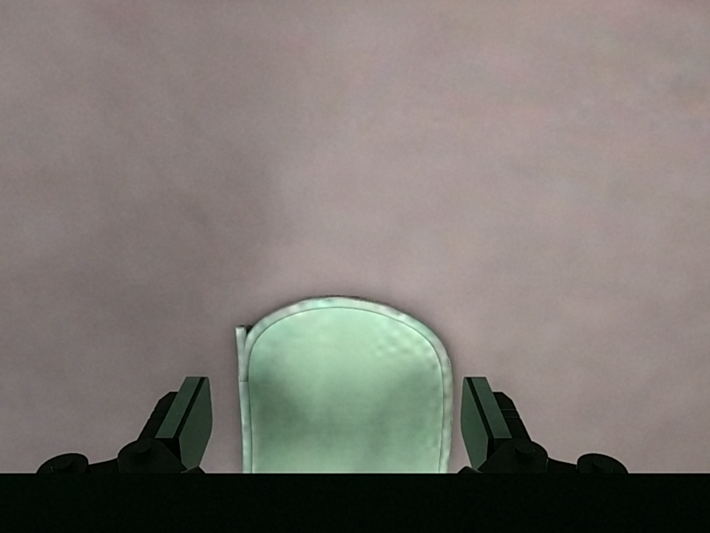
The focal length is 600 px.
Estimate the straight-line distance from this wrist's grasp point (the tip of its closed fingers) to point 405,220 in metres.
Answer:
0.066

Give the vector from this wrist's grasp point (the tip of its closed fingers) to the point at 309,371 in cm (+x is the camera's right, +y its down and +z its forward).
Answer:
(-1.1, -0.3, 2.2)

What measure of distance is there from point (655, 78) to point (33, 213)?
22.2 cm

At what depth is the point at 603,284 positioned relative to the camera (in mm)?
227

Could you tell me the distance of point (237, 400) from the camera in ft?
0.790

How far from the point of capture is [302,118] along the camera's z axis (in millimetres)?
205

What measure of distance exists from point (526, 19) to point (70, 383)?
0.707 ft

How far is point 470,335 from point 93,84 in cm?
16.2

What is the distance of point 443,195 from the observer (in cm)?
21.5

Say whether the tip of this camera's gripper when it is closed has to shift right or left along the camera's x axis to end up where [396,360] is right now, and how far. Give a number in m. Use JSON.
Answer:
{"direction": "right", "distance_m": 0.022}

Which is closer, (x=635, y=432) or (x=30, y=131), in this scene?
(x=30, y=131)

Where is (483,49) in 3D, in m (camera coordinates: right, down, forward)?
(0.042, -0.072, 0.199)

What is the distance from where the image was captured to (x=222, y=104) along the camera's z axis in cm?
20.3

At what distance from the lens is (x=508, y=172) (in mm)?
212

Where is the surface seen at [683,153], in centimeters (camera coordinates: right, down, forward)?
(11.5, -3.9, 21.1)

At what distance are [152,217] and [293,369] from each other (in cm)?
7.7

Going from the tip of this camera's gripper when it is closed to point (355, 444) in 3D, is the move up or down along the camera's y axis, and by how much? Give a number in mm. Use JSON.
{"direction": "down", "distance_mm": 28}

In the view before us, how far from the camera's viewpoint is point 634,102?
0.205 meters

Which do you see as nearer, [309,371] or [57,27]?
[57,27]

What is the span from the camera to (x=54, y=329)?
0.753ft

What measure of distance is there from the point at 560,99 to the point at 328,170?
8.3 cm

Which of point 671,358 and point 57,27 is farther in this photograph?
point 671,358

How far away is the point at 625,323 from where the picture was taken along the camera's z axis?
0.761ft

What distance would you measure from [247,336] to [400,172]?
0.084 meters

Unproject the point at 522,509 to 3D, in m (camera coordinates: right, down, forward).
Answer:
(0.013, 0.018, 0.045)
